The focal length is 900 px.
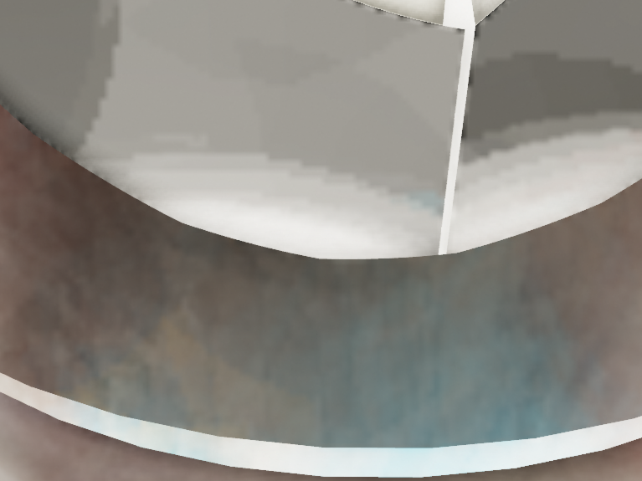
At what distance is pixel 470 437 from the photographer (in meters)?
0.023

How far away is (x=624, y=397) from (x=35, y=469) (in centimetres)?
1.9

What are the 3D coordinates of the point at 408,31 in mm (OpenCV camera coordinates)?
(2, -4, 18)

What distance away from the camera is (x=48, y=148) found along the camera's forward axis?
17 mm

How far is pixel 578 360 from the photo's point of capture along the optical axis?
0.021 m

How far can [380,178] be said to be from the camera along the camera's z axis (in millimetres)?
21

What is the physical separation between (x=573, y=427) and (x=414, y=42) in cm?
1.1

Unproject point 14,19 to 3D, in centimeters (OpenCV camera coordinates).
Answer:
(-0.7, -0.5, 2.0)

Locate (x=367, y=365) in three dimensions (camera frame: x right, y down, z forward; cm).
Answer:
(0.1, 0.3, 2.1)

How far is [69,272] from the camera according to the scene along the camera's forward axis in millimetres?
20

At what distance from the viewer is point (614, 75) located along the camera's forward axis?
19 millimetres

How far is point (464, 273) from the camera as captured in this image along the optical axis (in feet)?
0.060

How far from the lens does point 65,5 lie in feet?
0.062

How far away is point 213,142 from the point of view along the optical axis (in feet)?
0.068
